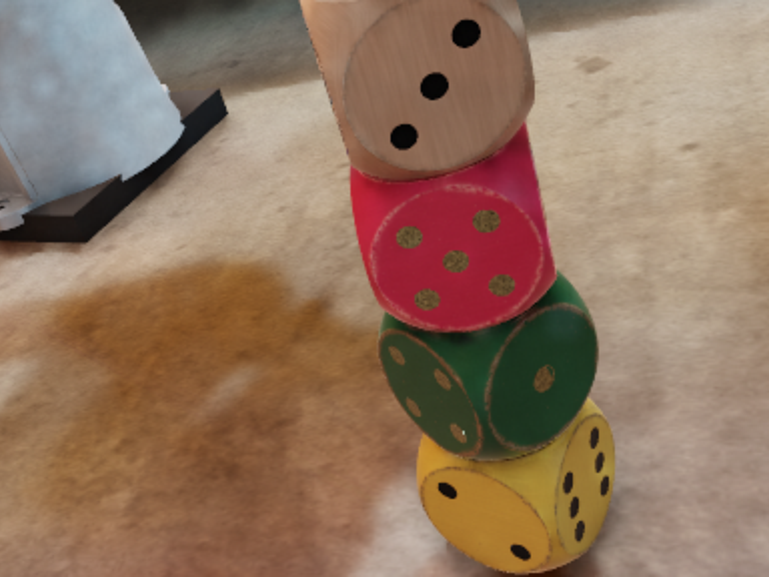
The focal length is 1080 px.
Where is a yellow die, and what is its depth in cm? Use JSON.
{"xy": [463, 505], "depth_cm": 34.7}
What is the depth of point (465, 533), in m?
0.355
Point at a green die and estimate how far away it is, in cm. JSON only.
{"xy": [455, 379], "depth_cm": 30.8}
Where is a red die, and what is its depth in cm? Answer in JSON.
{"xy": [417, 245], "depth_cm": 29.0}
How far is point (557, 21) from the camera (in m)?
0.740
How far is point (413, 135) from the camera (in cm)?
27.3
